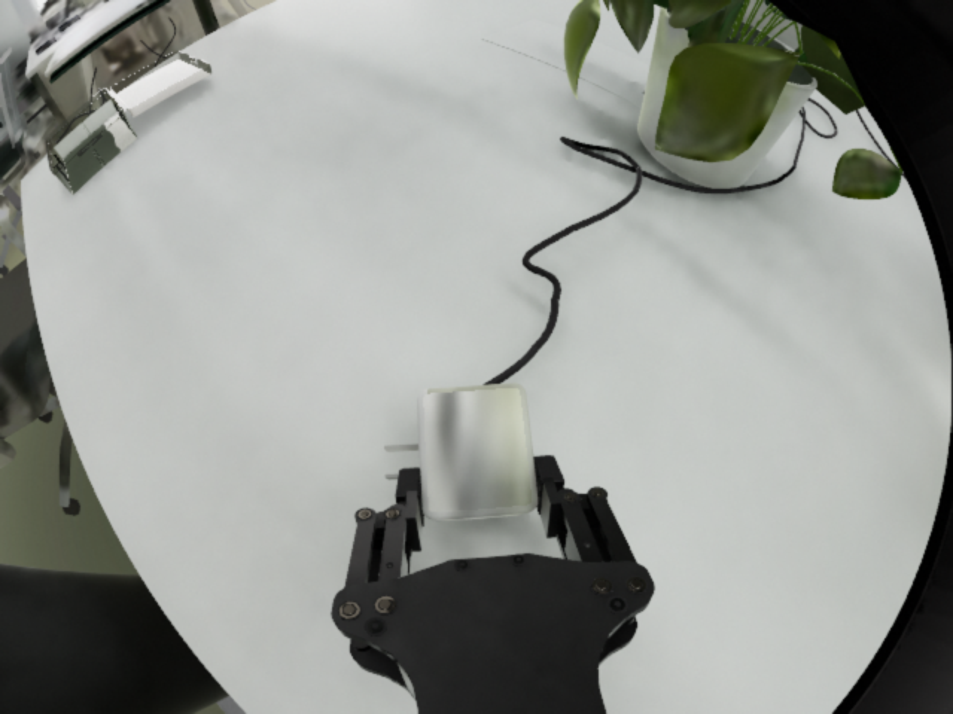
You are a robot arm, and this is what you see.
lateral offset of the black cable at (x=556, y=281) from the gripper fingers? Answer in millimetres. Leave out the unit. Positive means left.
-50
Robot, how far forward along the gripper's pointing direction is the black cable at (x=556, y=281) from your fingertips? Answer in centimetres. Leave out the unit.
8.8
